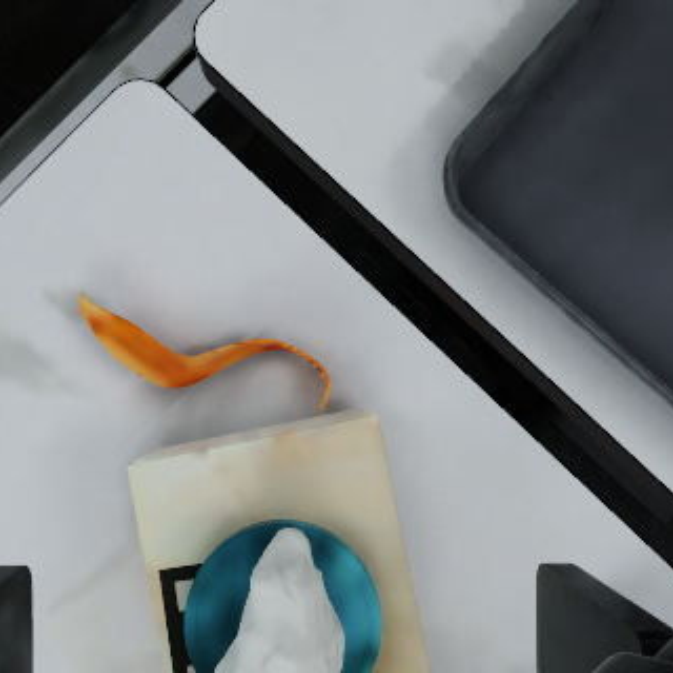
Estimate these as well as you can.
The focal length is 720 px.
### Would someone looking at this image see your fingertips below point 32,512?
Yes.

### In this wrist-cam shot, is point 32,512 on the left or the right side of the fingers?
My answer: left.

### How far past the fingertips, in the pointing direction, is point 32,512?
Looks like 199 millimeters.

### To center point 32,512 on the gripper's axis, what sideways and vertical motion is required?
It's 120 millimeters to the left and 21 millimeters down in the gripper's frame.

